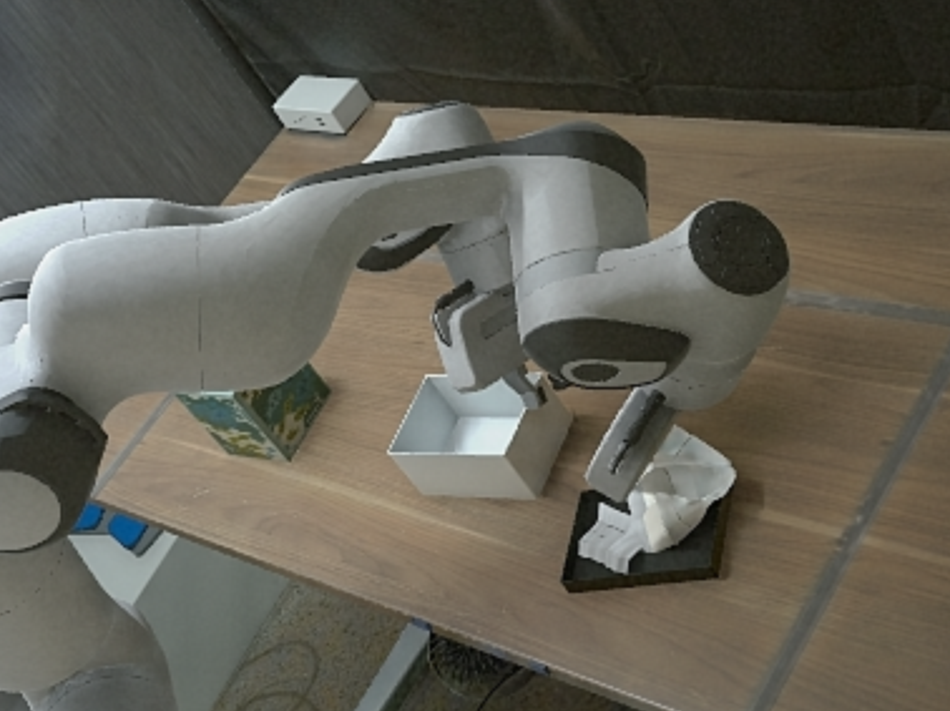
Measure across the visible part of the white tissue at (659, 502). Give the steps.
Physical size ~ 15.5 cm
Edges: (604, 562), (711, 447)
Size in the image = sqrt((711 - 604)**2 + (562 - 447)**2) = 157 px
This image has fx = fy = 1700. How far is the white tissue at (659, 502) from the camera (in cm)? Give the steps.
Distance = focal length * physical size / size in the image = 1700 * 15.5 / 157 = 167.8 cm
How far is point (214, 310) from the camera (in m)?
1.072
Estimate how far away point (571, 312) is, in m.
1.105
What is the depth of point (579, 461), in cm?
181.0
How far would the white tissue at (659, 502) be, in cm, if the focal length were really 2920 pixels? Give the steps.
Distance = focal length * physical size / size in the image = 2920 * 15.5 / 157 = 288.3 cm
